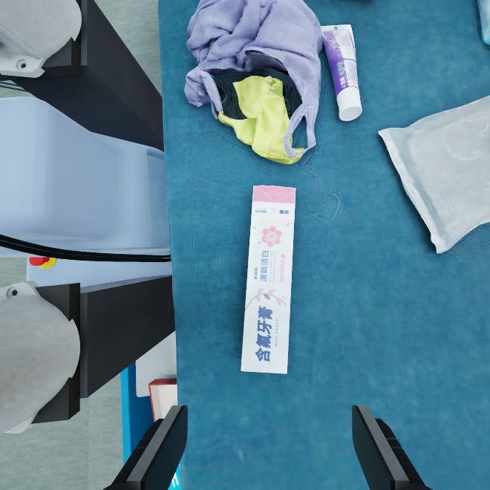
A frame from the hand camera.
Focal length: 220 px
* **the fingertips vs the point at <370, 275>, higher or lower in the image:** lower
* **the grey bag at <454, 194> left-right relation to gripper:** right
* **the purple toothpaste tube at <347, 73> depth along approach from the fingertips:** 184 mm
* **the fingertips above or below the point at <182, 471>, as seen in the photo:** above
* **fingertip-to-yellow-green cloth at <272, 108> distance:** 337 mm
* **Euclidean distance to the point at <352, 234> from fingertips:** 250 mm
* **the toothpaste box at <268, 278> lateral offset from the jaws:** left by 5 mm
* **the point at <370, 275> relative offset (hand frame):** right by 140 mm, up by 41 mm, forward by 192 mm
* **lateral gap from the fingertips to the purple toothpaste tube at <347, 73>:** right by 109 mm
